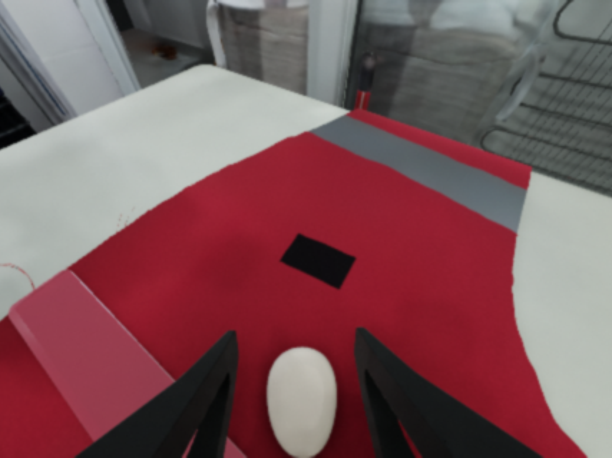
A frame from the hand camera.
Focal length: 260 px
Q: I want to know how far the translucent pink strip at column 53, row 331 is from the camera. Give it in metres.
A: 0.130 m.
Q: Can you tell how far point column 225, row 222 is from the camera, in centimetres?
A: 18.1 cm.
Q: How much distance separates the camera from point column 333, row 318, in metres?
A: 0.143 m.
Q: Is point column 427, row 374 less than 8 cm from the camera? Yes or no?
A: No.
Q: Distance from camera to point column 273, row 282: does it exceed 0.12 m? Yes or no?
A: Yes.
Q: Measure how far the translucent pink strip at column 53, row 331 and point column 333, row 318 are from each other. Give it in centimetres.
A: 14.8 cm.
